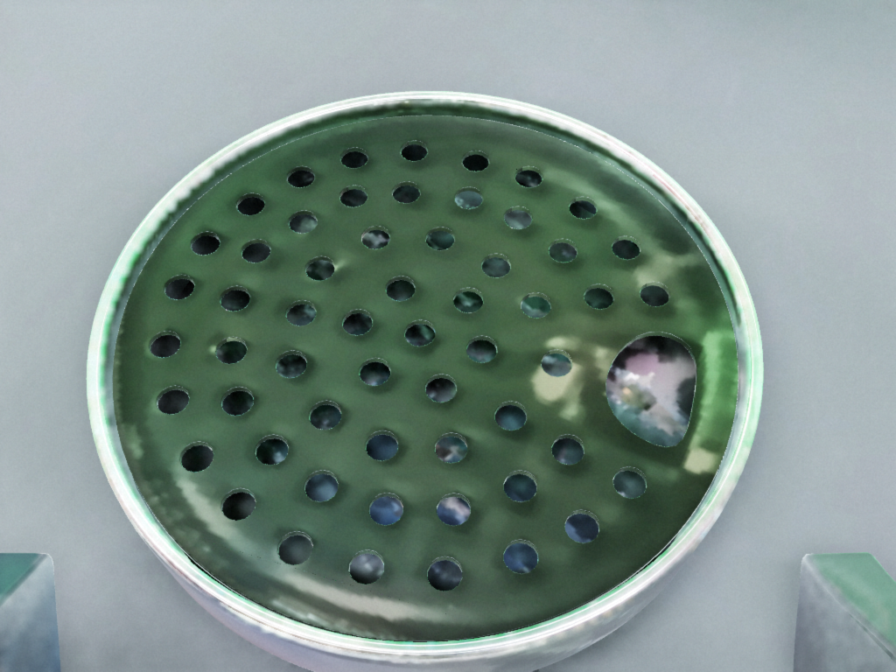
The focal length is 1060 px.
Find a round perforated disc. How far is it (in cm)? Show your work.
Position in the image: (479, 319)
Endpoints: (86, 381), (762, 381)
Apparent size = 762 - 86 = 676 px
Actual size ~ 8.9 cm
Distance = focal length * actual size / apparent size = 1060 * 8.9 / 676 = 14.0 cm
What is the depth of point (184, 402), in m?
0.15
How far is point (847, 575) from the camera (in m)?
0.11
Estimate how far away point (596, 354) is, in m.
0.14
